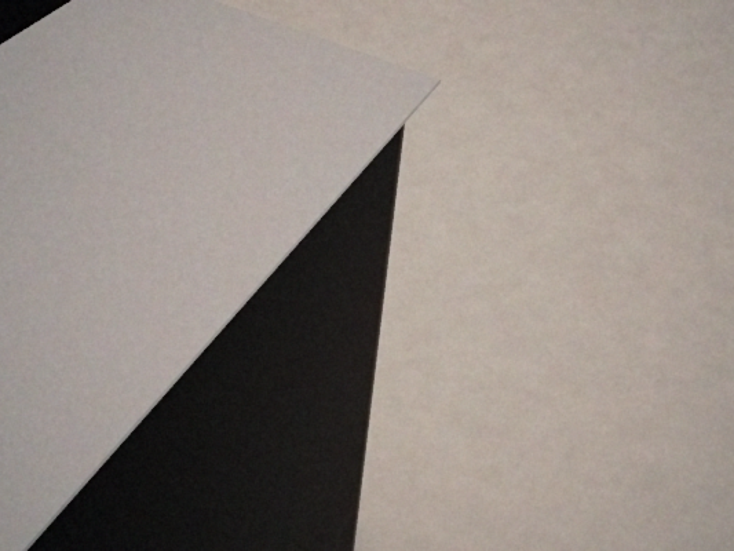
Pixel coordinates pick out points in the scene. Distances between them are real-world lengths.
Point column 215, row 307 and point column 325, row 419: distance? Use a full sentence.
Going straight from point column 215, row 307 to point column 325, row 419 covers 9.8 in.
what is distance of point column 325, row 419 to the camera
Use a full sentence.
The distance between the camera and point column 325, row 419 comes out to 48.0 in.
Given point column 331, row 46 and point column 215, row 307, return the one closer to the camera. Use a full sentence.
For point column 331, row 46 versus point column 215, row 307, closer to the camera is point column 215, row 307.
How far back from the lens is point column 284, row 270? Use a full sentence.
The photo places point column 284, row 270 at a depth of 41.6 in.
